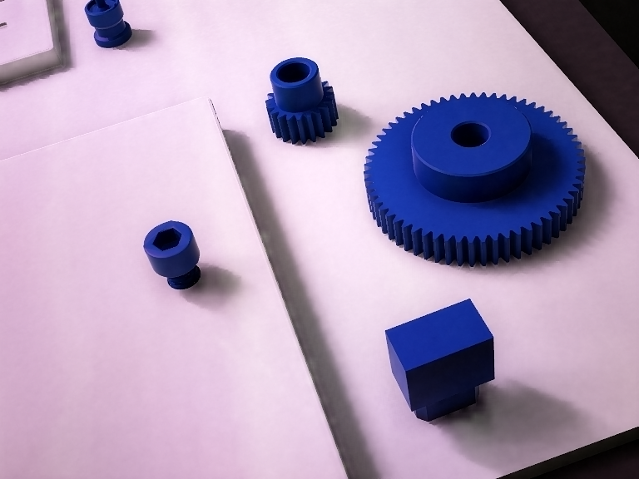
Work out whether pixel (601, 404) or pixel (168, 112) is the more distant one.
Answer: pixel (168, 112)
Work out whether pixel (436, 271) or pixel (284, 394) is the more distant one.
Answer: pixel (436, 271)
Work out whether pixel (165, 89) or pixel (547, 178) is the more distant one.
Answer: pixel (165, 89)
Give an estimate of the distance between pixel (324, 346) and pixel (284, 394). [cm]
Answer: roughly 2.8 cm
